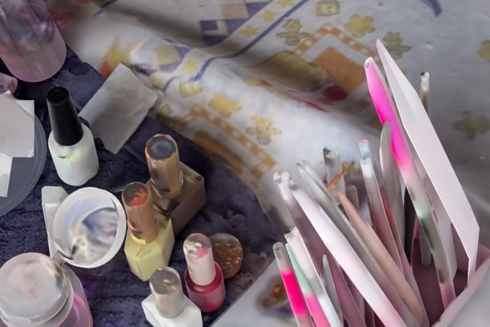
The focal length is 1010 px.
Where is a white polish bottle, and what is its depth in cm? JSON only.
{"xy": [75, 157], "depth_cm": 61.4}
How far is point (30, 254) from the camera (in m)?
0.539
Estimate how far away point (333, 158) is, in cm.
46.5
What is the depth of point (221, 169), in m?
0.644
